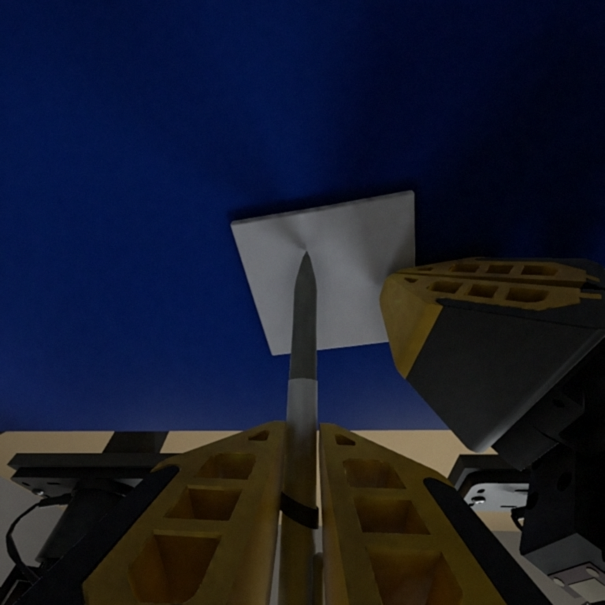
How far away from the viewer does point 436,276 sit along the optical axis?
108 mm

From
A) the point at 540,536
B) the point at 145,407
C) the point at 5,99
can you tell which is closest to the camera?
the point at 540,536

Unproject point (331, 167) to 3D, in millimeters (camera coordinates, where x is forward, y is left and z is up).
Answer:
(103, -11, 51)

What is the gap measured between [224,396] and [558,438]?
0.587 ft

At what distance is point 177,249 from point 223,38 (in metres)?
0.08

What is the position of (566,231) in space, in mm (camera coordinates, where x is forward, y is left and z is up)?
(114, -110, 30)

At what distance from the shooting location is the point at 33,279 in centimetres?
14.2

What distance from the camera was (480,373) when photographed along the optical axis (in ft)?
0.28

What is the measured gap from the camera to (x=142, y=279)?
139 millimetres

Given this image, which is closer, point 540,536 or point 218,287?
point 540,536

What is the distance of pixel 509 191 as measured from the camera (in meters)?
0.10

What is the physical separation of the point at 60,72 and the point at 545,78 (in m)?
0.16

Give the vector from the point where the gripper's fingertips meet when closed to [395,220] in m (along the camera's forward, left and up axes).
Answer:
(0.022, -0.038, 0.076)

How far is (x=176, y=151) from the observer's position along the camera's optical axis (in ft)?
0.34

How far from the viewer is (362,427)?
8.41 inches

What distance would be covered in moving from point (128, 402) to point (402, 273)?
21.7 cm

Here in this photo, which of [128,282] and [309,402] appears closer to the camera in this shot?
[309,402]

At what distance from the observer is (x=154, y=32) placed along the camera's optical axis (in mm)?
83

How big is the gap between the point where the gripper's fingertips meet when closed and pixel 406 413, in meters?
0.14

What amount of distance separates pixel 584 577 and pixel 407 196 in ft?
0.39

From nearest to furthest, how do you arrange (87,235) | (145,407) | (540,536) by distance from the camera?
(540,536) → (87,235) → (145,407)

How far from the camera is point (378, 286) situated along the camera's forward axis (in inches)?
5.13

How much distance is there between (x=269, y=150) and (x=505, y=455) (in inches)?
5.42

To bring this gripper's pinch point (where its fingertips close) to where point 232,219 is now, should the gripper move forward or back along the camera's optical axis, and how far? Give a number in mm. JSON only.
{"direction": "forward", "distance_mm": 29}

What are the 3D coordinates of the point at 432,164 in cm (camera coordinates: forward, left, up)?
(10.1, -4.8, 5.1)

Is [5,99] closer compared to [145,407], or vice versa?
[5,99]

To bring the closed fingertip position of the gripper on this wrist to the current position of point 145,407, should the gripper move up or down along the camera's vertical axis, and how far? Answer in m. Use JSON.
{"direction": "down", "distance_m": 0.039}
